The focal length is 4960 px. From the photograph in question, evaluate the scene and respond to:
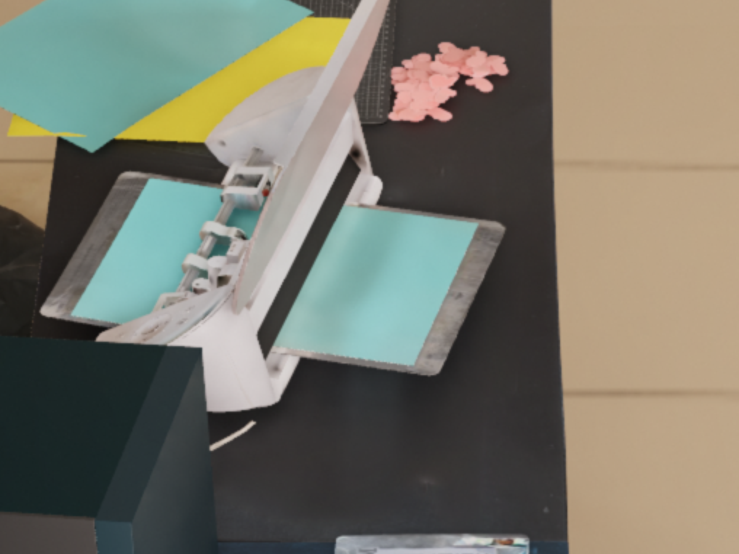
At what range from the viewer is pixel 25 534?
3646 millimetres

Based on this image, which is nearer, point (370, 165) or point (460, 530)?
point (460, 530)

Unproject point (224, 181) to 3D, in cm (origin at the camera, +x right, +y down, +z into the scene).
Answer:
(-12.6, -8.4, 434.0)

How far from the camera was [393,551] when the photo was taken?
12.962ft

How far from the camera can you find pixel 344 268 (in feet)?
13.84

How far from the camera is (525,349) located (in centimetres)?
417.5

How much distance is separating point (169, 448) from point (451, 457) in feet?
1.29

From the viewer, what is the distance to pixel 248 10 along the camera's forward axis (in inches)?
181.53

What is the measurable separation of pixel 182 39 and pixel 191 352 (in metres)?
0.81

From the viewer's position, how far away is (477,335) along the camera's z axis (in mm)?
4194

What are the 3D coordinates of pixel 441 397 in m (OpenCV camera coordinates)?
(0.060, 0.100, 4.124)

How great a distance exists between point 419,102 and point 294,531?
615mm

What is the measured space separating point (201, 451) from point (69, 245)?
0.53 m

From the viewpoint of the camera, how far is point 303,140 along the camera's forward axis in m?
4.02

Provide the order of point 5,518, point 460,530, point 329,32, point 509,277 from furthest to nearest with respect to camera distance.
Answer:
point 329,32
point 509,277
point 460,530
point 5,518

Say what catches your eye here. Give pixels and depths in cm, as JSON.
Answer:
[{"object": "white cutting machine", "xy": [290, 156], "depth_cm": 399.4}, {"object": "teal cardstock sheet", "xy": [66, 57], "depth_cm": 455.6}]

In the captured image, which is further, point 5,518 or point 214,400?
point 214,400

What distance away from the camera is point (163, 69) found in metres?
4.54
